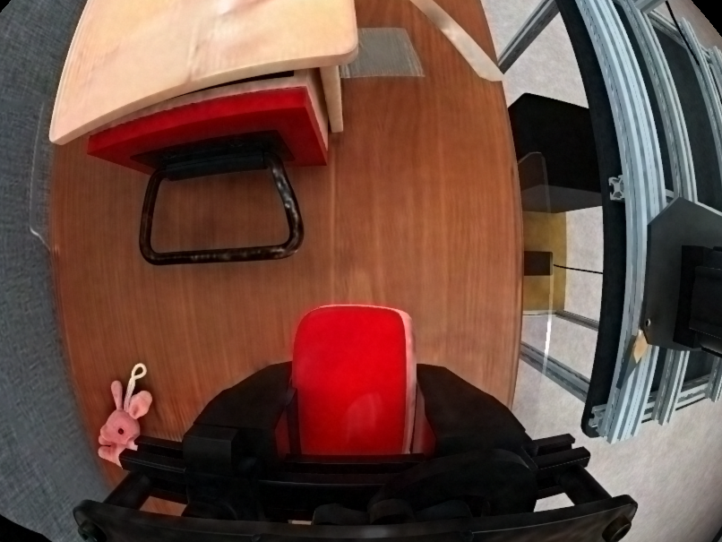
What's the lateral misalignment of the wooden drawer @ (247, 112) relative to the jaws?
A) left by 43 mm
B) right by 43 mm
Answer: A
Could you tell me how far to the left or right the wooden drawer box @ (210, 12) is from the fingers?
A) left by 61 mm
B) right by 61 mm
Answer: A
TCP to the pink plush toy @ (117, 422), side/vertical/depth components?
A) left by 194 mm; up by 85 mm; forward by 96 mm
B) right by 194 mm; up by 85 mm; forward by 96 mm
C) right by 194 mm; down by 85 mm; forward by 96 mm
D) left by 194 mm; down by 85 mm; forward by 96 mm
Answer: D
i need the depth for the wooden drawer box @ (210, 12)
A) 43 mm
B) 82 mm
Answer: B
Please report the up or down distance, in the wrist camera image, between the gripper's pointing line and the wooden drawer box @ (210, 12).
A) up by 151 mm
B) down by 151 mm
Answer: A
